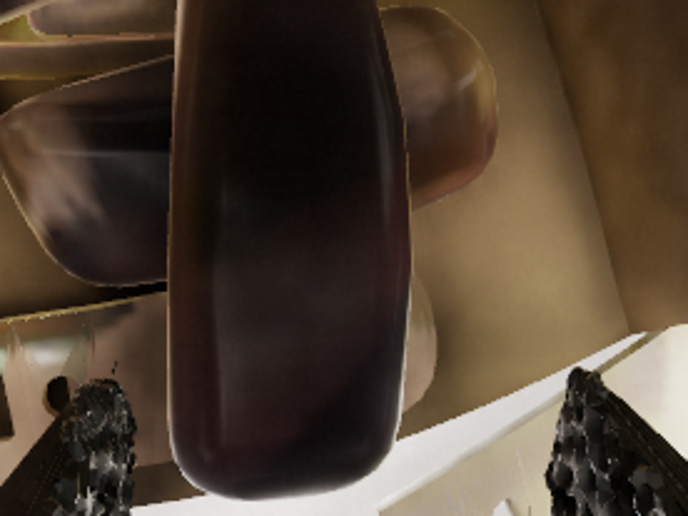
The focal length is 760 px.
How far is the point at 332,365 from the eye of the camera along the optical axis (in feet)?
0.407

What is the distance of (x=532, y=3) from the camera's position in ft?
0.590

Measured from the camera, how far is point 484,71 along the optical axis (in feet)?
0.495

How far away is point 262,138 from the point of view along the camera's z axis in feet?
0.392

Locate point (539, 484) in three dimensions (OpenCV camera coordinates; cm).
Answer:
(4.3, 4.9, 15.7)

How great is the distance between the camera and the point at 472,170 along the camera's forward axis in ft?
0.502

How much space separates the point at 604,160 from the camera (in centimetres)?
16.8

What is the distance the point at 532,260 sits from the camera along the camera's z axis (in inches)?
6.80

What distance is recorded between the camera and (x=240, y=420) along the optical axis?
0.122m

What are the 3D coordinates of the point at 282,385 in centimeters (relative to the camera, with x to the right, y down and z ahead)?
(-1.0, 2.1, 12.2)

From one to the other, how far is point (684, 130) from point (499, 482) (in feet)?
0.268

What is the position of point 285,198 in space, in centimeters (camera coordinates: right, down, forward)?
(-0.9, -1.0, 12.1)

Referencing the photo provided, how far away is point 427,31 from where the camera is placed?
151 millimetres
